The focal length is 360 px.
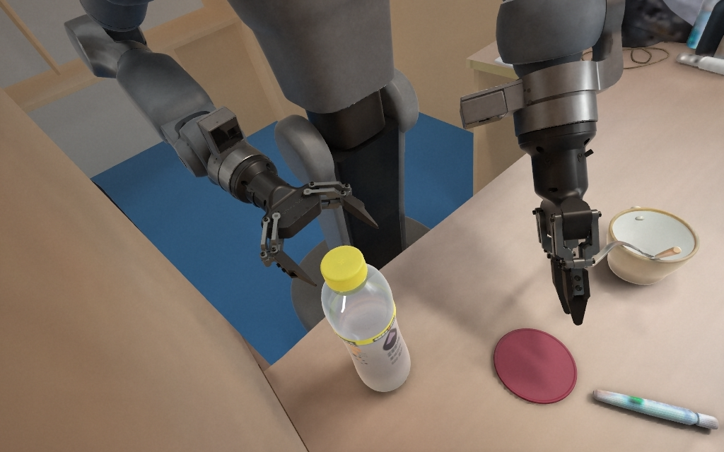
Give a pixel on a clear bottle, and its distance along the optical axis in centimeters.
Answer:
(383,354), 38.3 centimeters

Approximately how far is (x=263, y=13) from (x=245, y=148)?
0.176m

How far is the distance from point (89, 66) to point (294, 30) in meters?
0.428

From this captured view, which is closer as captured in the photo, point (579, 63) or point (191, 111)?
point (579, 63)

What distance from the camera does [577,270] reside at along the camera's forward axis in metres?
0.349

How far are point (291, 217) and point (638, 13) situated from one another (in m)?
1.018

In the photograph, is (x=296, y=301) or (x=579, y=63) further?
(x=296, y=301)

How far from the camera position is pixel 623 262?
0.458 m

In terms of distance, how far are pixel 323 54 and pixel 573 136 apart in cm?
34.4

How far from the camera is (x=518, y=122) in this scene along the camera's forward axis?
1.182ft

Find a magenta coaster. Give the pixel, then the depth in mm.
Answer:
(541,354), 443 mm

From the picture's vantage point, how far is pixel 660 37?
0.880m

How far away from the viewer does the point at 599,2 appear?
1.030ft

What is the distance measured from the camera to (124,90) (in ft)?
1.876

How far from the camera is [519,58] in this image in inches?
13.64

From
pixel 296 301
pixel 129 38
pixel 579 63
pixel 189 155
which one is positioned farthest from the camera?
pixel 296 301

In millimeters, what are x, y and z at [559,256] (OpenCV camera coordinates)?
(190, 30, 343)

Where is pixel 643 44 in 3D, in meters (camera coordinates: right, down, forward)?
(0.701, -0.452, 0.888)

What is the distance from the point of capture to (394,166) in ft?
2.562
